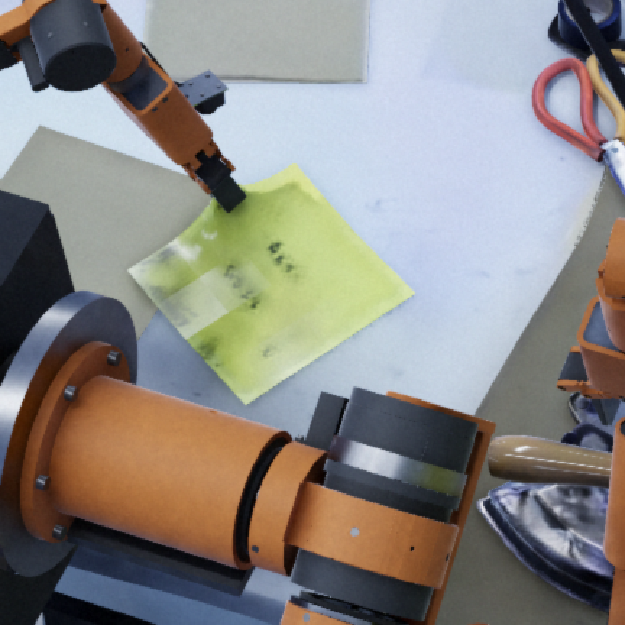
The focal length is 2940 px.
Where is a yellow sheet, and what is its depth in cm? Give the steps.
Pixel: (300, 298)
Edge pixels: (192, 348), (344, 220)
Size in the image = sqrt((344 - 192)^2 + (348 - 220)^2) = 199 px
Real size ≈ 17.4 cm
Distance from the camera = focal length * real size / size in the image = 2940 * 17.4 / 199 = 257.1 cm
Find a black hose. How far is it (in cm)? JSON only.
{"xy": [598, 44], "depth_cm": 189.3}
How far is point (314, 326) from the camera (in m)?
2.423
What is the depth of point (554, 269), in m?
2.451
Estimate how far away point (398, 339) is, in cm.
241.5
